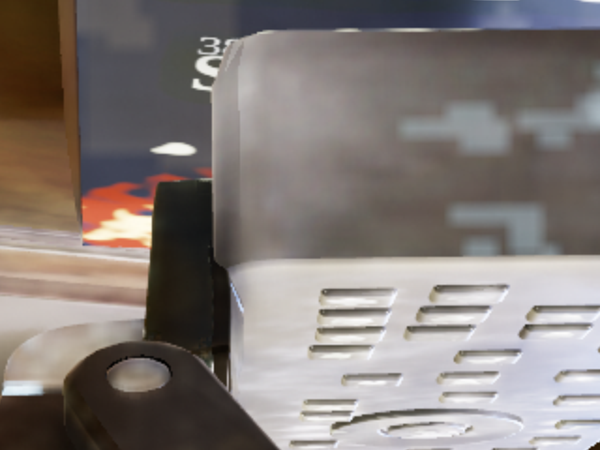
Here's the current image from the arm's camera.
In this image, the depth of the remote control located at x=439, y=224 is roughly 14.0 centimeters.
Point x=426, y=449 lies at roughly 24.2 centimeters from the camera.
The distance from the camera to point x=454, y=368 minus the distance to point x=392, y=132 comes out to 4.2 centimeters.
